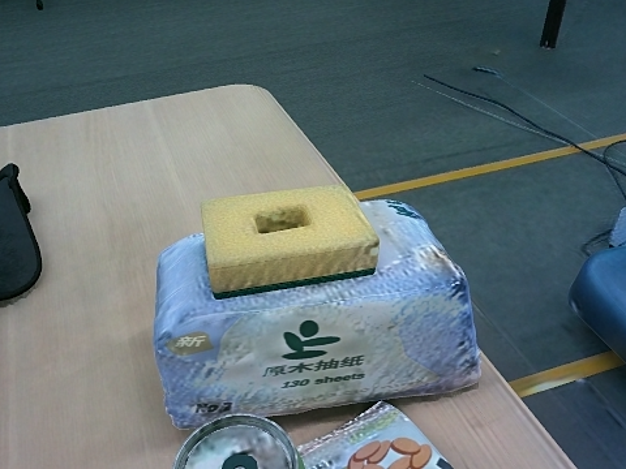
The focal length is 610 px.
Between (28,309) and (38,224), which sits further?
(38,224)

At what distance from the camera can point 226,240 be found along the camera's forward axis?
0.382 meters

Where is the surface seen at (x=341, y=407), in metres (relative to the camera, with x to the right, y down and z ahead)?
(0.021, 0.127, 0.451)

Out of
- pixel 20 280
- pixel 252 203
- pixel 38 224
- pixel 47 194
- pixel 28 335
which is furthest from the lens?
pixel 47 194

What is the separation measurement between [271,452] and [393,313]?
154 mm

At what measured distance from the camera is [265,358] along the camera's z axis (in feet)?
1.288

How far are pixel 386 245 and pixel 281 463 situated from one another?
200 millimetres

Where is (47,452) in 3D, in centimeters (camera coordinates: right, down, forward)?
(-18.5, 15.3, 42.6)

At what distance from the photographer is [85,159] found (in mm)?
739

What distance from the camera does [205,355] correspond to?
380mm

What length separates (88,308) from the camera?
53.8cm

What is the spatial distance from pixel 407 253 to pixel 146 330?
23.7cm

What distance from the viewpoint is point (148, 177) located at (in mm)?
703

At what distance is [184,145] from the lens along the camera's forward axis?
2.495 feet

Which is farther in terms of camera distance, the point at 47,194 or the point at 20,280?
the point at 47,194

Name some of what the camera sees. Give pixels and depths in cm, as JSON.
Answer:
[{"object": "yellow sponge", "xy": [295, 231], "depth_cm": 39.0}]

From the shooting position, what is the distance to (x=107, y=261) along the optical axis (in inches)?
23.15

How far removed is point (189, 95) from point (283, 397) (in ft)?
1.879
